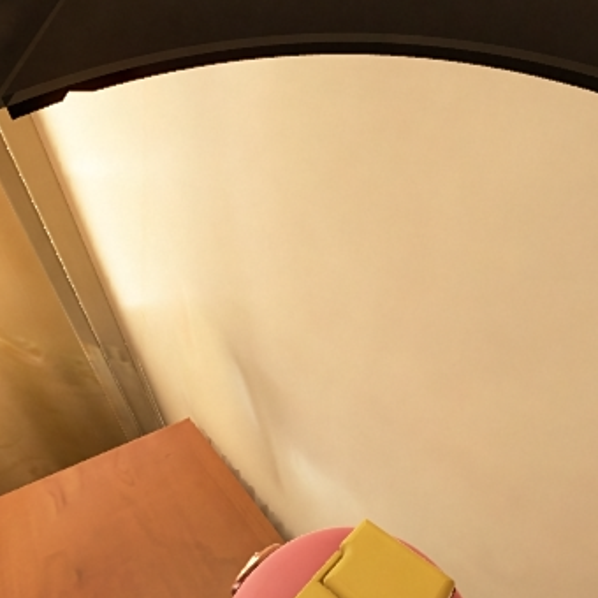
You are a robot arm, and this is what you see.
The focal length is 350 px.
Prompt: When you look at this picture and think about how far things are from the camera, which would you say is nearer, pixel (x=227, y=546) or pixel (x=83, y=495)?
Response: Going with pixel (x=227, y=546).

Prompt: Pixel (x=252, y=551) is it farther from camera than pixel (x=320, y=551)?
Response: yes

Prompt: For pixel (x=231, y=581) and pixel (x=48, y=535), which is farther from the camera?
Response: Pixel (x=48, y=535) lies farther out.

